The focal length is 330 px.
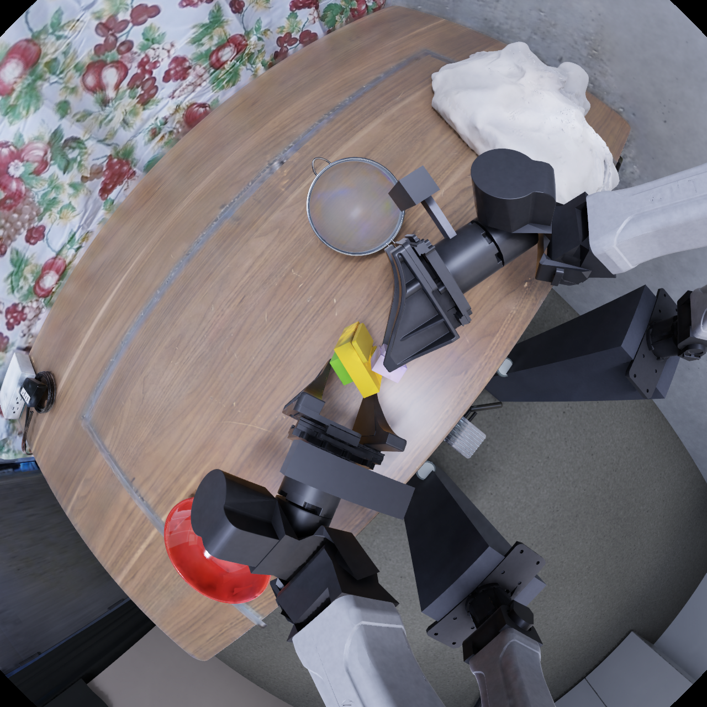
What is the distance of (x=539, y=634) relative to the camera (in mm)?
1026

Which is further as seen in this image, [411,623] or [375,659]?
[411,623]

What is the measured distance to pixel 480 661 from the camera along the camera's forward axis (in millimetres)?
210

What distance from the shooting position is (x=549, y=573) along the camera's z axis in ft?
3.561

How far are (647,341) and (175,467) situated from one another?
767 mm

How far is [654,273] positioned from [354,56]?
3.515 ft

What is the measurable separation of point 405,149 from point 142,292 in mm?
495

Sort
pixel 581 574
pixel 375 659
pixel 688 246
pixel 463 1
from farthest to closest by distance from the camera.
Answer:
pixel 581 574, pixel 463 1, pixel 688 246, pixel 375 659

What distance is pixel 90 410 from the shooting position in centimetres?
44.4

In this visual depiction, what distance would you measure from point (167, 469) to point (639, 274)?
1.372 meters

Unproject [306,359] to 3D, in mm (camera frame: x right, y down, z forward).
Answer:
(-61, 8, 424)

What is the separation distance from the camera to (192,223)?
0.472 m

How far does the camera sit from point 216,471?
231 millimetres

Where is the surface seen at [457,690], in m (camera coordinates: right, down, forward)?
(0.554, 1.791, 1.008)

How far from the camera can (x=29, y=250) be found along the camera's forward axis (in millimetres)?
379

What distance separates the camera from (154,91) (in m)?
0.394

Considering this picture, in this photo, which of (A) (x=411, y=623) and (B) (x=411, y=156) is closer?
(B) (x=411, y=156)
